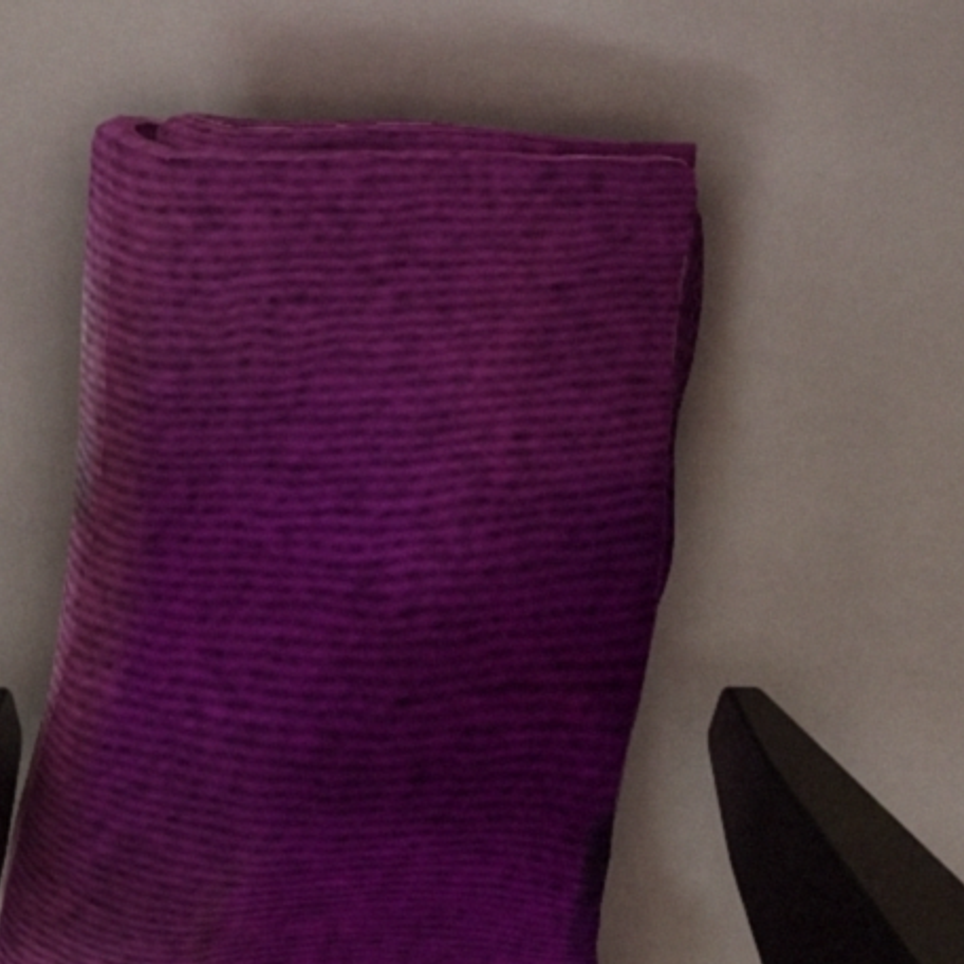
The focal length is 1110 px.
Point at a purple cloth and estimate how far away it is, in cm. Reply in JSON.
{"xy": [305, 383], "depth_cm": 11.9}
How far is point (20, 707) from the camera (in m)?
0.158
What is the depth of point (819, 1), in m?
0.133
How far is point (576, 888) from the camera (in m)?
0.137
